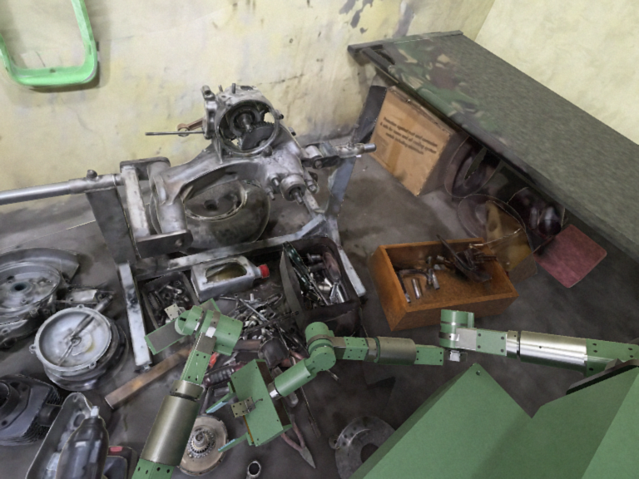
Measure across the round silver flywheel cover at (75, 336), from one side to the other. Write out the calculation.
Physical size ≈ 14.7 cm
Opposite edges: (66, 308), (85, 366)
Apparent size = sqrt((85 - 66)^2 + (366 - 308)^2) = 61 px
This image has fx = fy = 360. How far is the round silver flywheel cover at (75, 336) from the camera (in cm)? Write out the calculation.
Depth = focal length * physical size / apparent size = 360 * 14.7 / 61 = 86.8 cm
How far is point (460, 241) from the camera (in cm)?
130.4
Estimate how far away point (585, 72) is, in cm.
154.0
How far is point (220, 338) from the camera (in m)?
0.64
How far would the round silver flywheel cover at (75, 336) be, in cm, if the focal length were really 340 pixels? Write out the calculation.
Depth = focal length * physical size / apparent size = 340 * 14.7 / 61 = 81.9 cm
